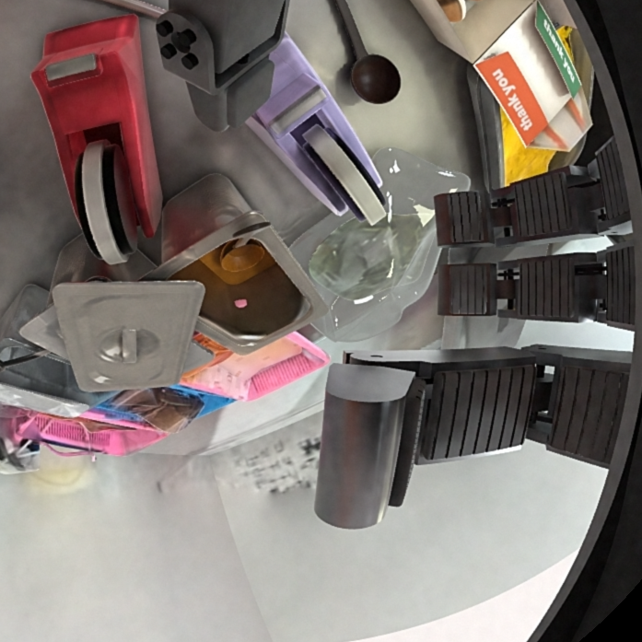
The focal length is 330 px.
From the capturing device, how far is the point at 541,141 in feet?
0.852

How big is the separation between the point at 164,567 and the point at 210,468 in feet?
1.837

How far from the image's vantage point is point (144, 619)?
62.0cm

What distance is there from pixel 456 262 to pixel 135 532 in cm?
114.6

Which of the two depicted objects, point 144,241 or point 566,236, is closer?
point 566,236

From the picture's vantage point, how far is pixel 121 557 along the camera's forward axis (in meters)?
0.702

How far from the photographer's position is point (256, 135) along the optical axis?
25.2cm

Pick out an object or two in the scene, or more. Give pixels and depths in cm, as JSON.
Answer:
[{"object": "red tape dispenser", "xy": [95, 118], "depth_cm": 13.7}, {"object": "purple tape dispenser", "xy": [297, 121], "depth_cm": 17.1}, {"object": "steel pan lid", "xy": [110, 329], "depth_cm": 22.2}, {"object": "small food box", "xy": [520, 85], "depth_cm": 21.4}]

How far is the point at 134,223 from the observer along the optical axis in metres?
0.210

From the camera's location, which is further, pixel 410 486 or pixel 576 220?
pixel 410 486

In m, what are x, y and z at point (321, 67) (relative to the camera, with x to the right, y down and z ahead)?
(0.008, -0.206, 0.217)

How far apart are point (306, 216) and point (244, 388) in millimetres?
400

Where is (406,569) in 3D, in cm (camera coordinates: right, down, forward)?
(34.6, 92.3, 98.0)

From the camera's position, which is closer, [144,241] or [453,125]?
[144,241]

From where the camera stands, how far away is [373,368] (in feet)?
0.223

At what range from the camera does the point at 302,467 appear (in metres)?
1.248

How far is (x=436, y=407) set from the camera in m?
0.068

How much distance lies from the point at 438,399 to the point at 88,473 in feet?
3.617
